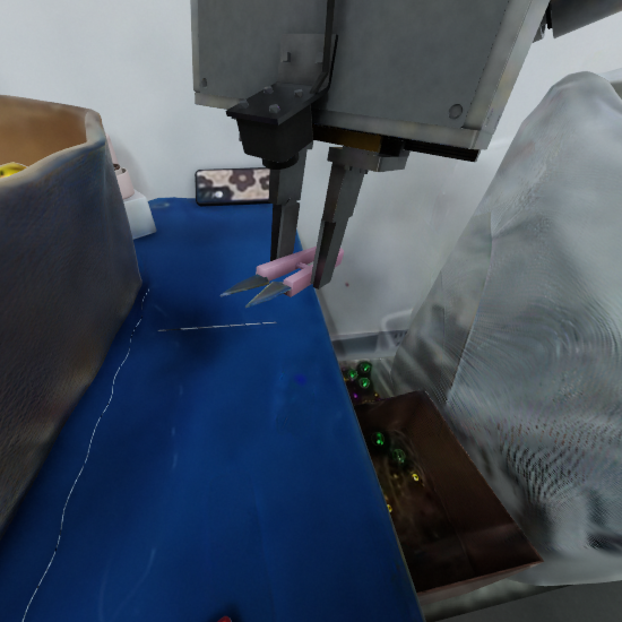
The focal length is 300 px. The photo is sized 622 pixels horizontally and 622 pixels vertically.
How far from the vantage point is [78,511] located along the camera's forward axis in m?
0.202

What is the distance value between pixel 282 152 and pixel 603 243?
320 millimetres

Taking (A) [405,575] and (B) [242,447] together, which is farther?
(B) [242,447]

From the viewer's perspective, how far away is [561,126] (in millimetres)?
348

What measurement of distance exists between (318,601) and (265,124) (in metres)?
0.247

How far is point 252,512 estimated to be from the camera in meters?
0.209

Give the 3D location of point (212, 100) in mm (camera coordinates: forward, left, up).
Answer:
(159, 55, 115)

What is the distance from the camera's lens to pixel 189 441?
242mm

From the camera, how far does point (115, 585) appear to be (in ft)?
0.580

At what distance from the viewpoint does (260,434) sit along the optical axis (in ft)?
0.820

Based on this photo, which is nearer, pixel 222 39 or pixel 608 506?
pixel 222 39

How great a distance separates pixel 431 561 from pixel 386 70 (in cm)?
77.1

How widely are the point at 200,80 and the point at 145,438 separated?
0.836ft

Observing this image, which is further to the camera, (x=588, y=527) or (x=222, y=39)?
(x=588, y=527)

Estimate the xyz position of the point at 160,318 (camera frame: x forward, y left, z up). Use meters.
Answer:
(0.348, 0.180, -0.008)

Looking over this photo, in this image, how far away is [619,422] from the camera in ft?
1.019

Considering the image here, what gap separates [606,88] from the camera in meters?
0.323
